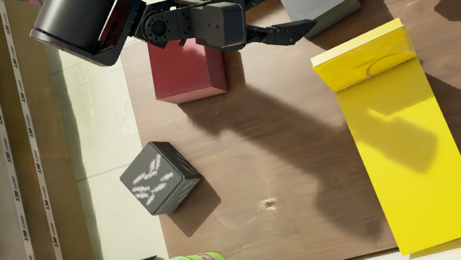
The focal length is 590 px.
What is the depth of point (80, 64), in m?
2.161
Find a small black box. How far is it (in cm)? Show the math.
Pixel: (168, 174)
Opposite edges: (136, 155), (182, 200)
Size in the image = √((182 - 136)² + (200 - 155)²) = 64 px
Actual size ≈ 12.4 cm
Distance = focal length · actual size / size in the image = 590 · 12.4 / 64 = 114.3 cm
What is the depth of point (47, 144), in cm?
198.9
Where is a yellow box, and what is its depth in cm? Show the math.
Pixel: (420, 202)
Opposite edges: (354, 38), (448, 241)
Size in the image = √((448 - 354)² + (241 - 38)²) = 224 px
Actual size ≈ 32.8 cm
Distance = focal length · actual size / size in the image = 590 · 32.8 / 224 = 86.4 cm
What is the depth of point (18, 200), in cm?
177.3
